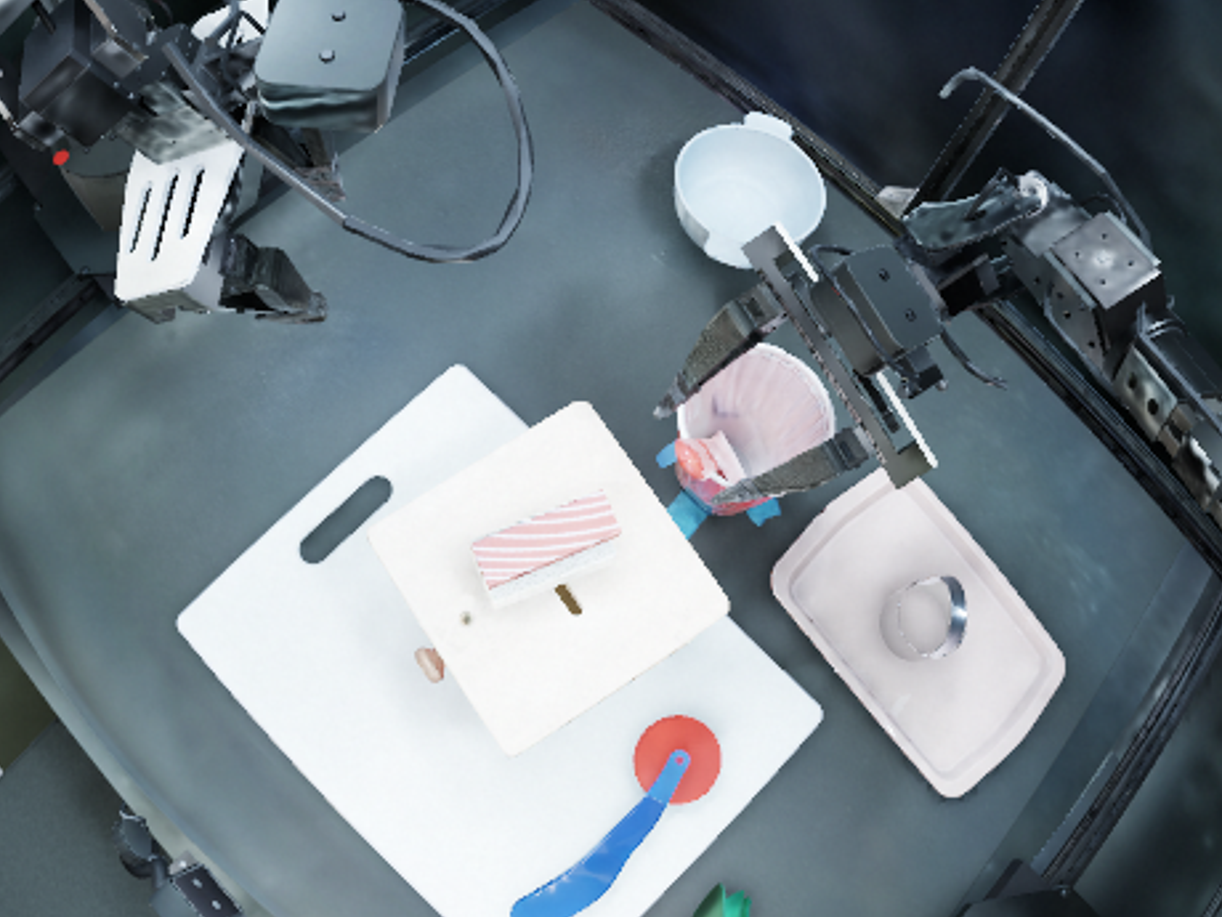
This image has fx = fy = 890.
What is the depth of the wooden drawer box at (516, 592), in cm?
51.9
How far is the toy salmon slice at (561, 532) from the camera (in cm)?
46.3
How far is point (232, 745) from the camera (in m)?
0.558
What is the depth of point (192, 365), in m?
0.635
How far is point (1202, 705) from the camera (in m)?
0.600
